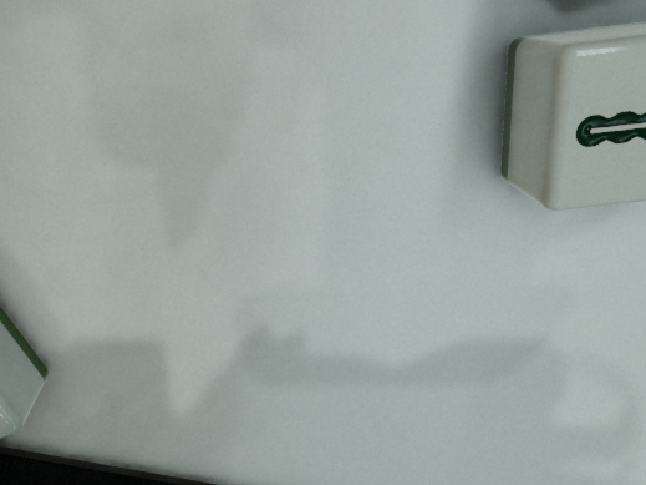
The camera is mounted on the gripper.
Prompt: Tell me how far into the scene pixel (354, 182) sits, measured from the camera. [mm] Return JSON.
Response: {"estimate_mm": 131}

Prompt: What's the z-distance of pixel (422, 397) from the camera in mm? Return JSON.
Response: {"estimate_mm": 162}

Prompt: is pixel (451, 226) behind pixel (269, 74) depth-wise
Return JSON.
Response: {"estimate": true}

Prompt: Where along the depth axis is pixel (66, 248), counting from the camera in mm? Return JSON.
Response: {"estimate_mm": 126}

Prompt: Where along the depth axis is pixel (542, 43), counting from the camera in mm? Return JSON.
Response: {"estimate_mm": 111}

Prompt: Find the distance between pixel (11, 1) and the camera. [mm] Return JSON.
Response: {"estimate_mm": 101}

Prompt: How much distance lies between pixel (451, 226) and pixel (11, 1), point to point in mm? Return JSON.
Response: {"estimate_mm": 113}

